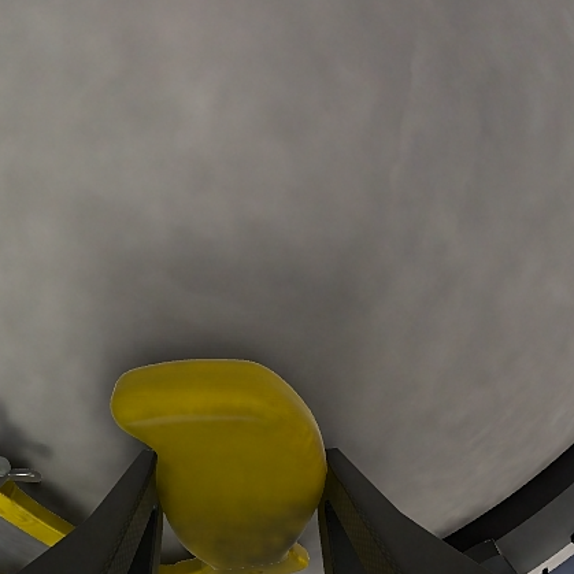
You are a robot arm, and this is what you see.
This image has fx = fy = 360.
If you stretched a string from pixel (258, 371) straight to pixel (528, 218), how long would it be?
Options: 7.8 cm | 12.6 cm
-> 7.8 cm
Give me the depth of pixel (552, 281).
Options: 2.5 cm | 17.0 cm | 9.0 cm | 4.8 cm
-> 9.0 cm
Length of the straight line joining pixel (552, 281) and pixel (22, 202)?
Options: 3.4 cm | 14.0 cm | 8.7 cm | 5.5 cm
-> 14.0 cm
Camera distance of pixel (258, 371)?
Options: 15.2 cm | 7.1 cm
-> 7.1 cm
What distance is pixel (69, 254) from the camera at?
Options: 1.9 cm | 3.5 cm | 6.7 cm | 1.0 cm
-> 6.7 cm
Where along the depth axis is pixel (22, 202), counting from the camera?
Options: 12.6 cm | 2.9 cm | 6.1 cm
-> 6.1 cm
